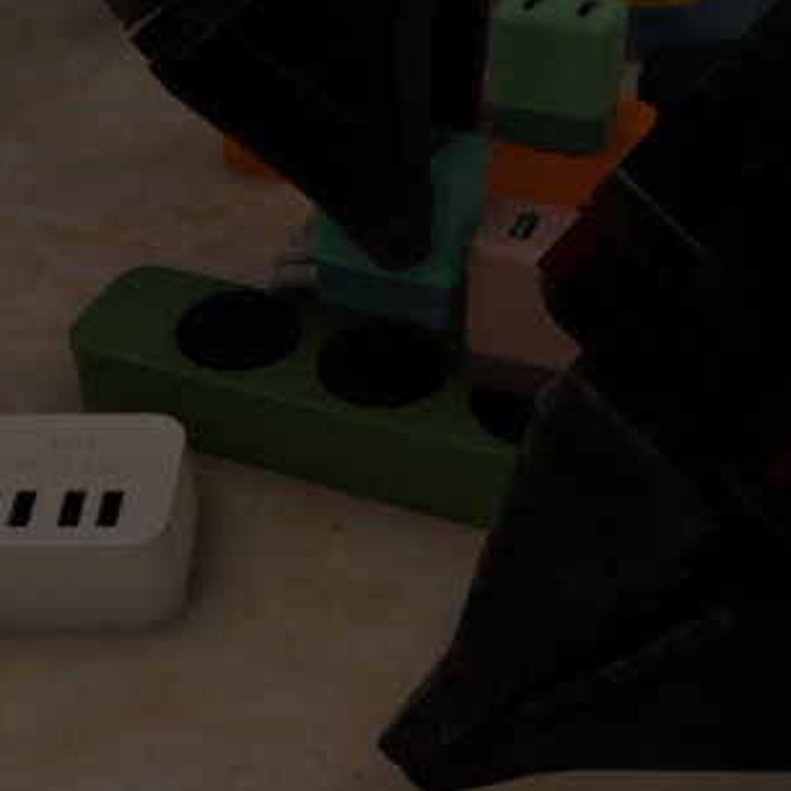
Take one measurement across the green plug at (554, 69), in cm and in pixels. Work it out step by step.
Physical span: about 4.4 cm
Opposite edges: (488, 62), (620, 77)
Apparent span = sqrt((620 - 488)^2 + (77 - 62)^2) = 133 px
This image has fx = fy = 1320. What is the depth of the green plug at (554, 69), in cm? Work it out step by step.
Distance = focal length * physical span / apparent span = 1320 * 4.4 / 133 = 43.7 cm
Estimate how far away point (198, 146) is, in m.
0.530
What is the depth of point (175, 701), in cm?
31.7
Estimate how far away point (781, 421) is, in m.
0.118
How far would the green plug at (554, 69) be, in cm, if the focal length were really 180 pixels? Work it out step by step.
Distance = focal length * physical span / apparent span = 180 * 4.4 / 133 = 6.0 cm
